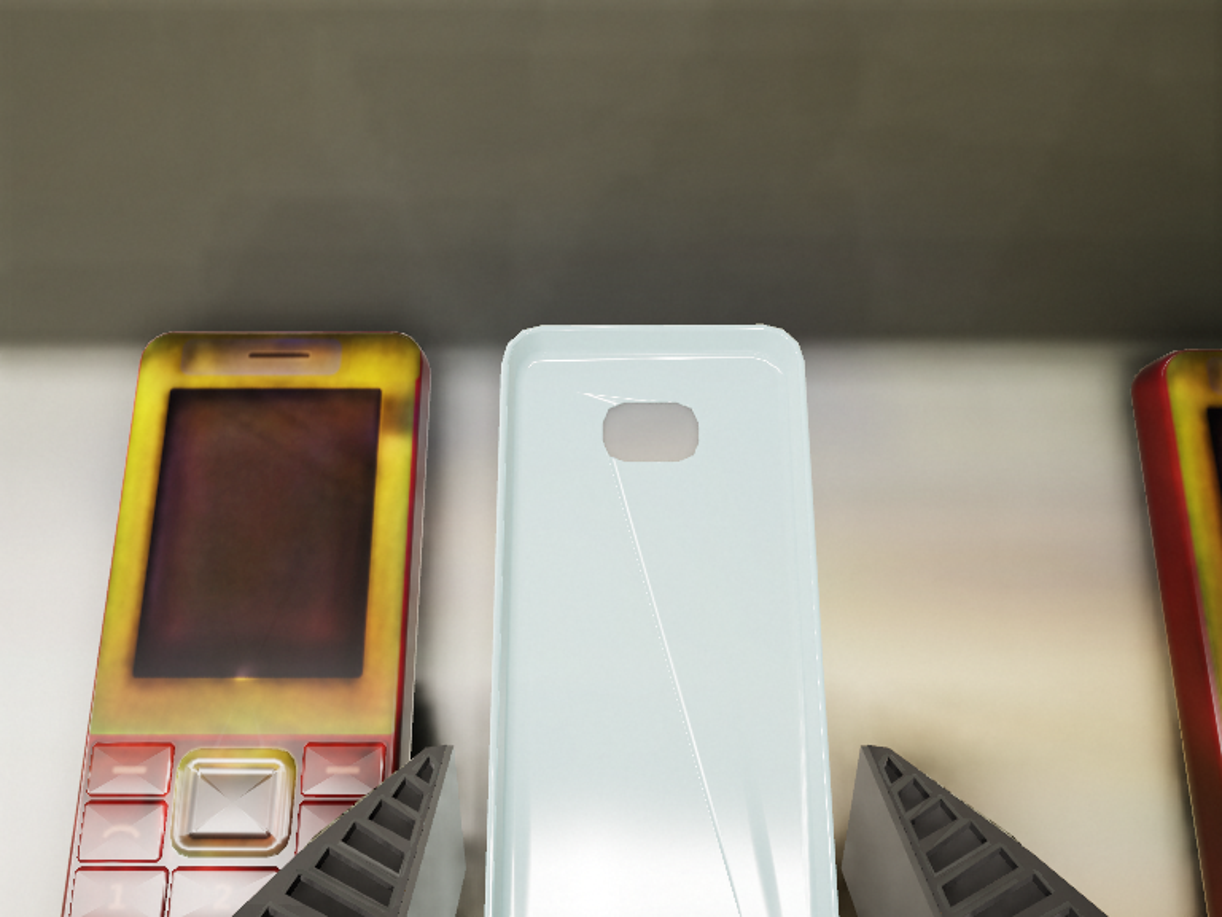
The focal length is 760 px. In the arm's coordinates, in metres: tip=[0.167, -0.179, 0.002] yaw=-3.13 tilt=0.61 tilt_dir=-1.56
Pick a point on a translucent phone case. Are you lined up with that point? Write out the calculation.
Translucent phone case: at (642, 671)
Spot straight below the gripper: (650, 769)
Offset right in the picture ≈ -0.002 m
Offset up in the picture ≈ 0.018 m
Picture right, in the arm's axes = (cos(yaw), sin(yaw)) = (cos(-3.13), sin(-3.13)) = (-1.000, -0.012)
Picture up, in the arm's axes = (-sin(yaw), cos(yaw)) = (0.012, -1.000)
Move = offset right * picture right + offset up * picture up = -0.002 * (-1.000, -0.012) + 0.018 * (0.012, -1.000) = (0.002, -0.018) m
Goal = tip + move = (0.167, -0.179) + (0.002, -0.018) = (0.169, -0.197) m
Distance to move = sqrt(0.002^2 + (-0.018)^2) = 0.018 m
Lined up (within 0.02 m)? 0.018 < 0.02, so yes
